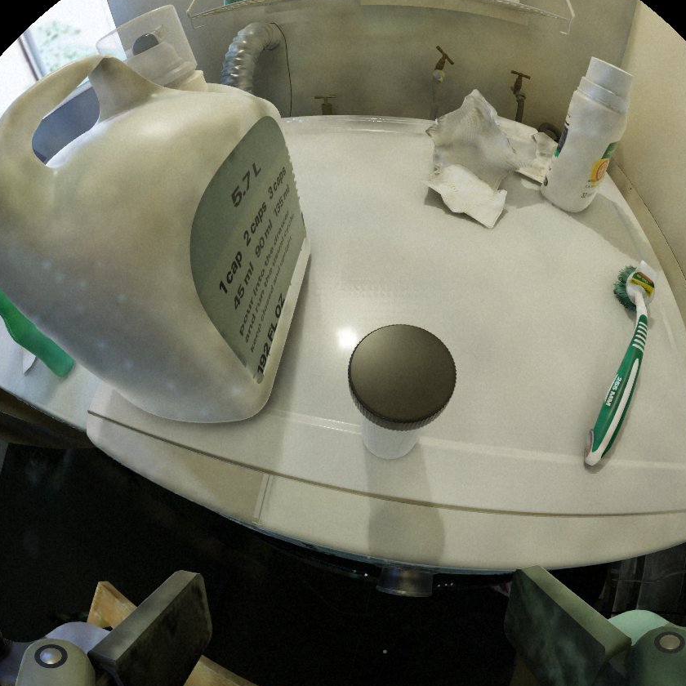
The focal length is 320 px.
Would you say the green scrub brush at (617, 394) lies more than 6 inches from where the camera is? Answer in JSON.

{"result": true}

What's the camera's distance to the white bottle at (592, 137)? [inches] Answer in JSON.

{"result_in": 10.3}

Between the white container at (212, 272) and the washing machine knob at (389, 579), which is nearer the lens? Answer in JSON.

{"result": "white container"}

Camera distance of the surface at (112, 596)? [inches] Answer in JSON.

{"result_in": 13.2}

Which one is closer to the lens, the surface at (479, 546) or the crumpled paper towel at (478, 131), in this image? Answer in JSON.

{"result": "surface at (479, 546)"}

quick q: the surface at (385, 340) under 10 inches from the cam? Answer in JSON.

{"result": true}

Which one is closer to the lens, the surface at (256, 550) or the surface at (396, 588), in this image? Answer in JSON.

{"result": "surface at (396, 588)"}

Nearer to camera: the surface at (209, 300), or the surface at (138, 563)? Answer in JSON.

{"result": "surface at (209, 300)"}

